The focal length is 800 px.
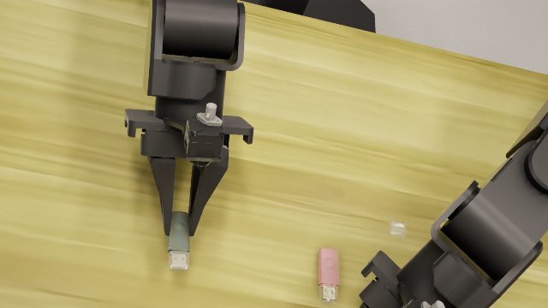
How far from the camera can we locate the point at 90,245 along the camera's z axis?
0.706 meters

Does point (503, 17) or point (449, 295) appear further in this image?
point (503, 17)

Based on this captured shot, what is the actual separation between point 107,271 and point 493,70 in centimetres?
49.7

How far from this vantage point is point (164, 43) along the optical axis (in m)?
0.630

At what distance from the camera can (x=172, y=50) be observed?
63.8cm

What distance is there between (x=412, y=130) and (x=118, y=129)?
0.309 metres

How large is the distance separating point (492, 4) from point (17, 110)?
5.049 feet

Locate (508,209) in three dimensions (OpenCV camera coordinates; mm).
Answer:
(180, 42, 612)

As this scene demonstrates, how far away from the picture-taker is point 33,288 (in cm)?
67.7

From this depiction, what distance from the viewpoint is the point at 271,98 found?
826 mm

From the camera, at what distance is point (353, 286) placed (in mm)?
748

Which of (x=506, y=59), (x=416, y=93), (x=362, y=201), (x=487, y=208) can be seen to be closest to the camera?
(x=487, y=208)

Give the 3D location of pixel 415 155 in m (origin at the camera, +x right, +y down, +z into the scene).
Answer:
(0.149, 0.001, 0.836)

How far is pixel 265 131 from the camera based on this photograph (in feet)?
2.644

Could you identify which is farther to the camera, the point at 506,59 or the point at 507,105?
the point at 506,59

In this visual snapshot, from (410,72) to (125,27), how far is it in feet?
1.034

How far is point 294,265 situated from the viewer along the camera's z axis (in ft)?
2.441
